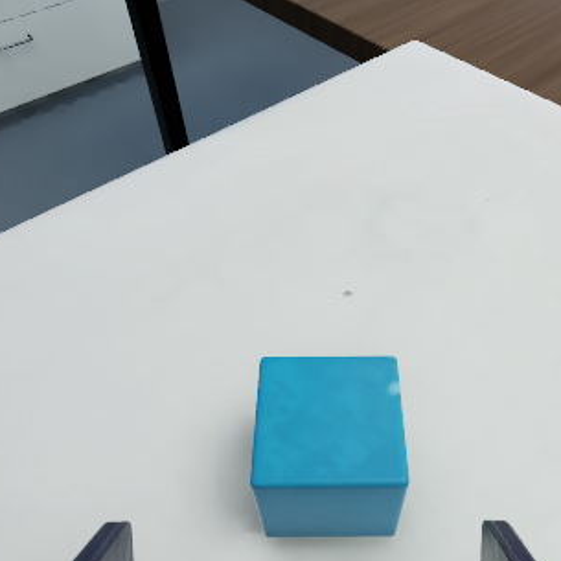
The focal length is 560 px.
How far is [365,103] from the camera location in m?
0.41

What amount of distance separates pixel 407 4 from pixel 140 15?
23.70 inches

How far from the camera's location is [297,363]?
19.8 centimetres

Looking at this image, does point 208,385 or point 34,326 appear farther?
point 34,326

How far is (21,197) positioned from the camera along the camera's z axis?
1.63 meters

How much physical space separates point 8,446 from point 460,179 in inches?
11.13

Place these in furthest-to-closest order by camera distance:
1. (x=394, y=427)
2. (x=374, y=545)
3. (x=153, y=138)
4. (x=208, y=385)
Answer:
(x=153, y=138) → (x=208, y=385) → (x=374, y=545) → (x=394, y=427)

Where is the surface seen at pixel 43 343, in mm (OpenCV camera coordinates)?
(-113, 32, 279)

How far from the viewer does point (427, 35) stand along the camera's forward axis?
0.54 meters

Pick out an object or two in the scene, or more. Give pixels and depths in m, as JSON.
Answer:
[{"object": "blue cube", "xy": [341, 412], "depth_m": 0.183}]

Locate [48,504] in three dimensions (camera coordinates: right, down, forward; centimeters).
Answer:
(-9.1, 9.0, 22.0)

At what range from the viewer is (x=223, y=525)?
0.682 feet

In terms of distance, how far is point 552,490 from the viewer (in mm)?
206

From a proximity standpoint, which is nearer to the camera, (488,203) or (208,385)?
(208,385)

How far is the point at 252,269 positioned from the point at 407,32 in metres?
0.36

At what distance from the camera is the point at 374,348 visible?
262 millimetres

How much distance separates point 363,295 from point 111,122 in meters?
1.75

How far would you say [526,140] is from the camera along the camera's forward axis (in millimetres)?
372
